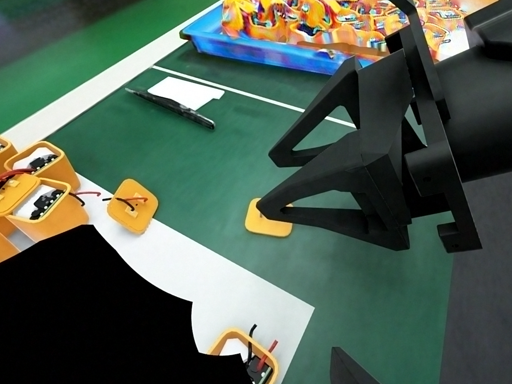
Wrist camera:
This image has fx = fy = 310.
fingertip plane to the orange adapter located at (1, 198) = 9.0 cm.
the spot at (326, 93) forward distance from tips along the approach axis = 8.7 cm.
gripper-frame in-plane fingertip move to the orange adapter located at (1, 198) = 15.5 cm left, 3.7 cm up.
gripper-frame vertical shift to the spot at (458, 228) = 4.5 cm up.
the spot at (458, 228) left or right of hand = Right.
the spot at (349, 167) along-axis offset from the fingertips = 2.2 cm.
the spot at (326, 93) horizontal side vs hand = Right.
